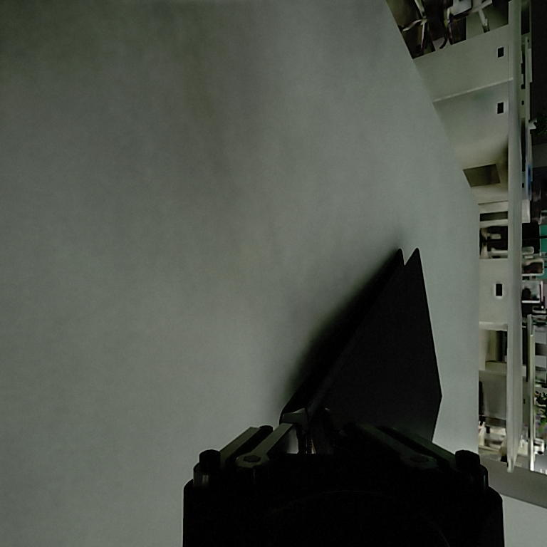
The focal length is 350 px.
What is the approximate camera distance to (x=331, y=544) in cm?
6.4

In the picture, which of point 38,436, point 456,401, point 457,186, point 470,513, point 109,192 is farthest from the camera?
point 457,186

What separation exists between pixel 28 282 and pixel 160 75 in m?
0.12

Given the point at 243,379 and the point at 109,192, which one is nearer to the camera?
the point at 109,192

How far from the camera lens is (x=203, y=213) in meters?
0.19

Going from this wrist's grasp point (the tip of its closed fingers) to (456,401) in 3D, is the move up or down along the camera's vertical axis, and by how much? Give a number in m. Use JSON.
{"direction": "down", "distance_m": 0.187}

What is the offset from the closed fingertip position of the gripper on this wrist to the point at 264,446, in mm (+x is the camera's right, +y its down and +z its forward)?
(-28, -27, -97)

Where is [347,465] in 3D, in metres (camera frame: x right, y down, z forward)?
(0.025, 0.065, 0.120)

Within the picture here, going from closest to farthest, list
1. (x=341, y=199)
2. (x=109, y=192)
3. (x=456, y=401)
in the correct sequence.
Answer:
(x=109, y=192)
(x=341, y=199)
(x=456, y=401)

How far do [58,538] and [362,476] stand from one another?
4.59 inches

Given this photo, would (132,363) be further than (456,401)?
No

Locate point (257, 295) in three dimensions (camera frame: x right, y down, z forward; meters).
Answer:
(-0.010, 0.015, 0.229)

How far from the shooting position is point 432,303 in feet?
1.97

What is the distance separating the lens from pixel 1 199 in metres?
0.12

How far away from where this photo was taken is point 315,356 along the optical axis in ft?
0.94

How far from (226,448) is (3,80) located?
0.487 feet

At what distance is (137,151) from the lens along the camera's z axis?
0.16 metres

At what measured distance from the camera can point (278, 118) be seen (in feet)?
0.82

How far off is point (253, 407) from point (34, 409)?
0.13m

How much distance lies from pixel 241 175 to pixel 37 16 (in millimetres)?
116

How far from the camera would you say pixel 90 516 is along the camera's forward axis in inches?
5.59

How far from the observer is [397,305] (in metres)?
0.36

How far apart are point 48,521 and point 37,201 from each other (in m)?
0.12

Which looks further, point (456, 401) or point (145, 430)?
point (456, 401)

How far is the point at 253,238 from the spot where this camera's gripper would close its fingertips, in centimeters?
11.5

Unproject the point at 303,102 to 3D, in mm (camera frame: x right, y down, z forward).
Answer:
(24, -136, 280)

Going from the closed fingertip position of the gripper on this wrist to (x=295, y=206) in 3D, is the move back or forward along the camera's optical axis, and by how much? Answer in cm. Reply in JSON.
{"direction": "forward", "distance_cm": 4.9}
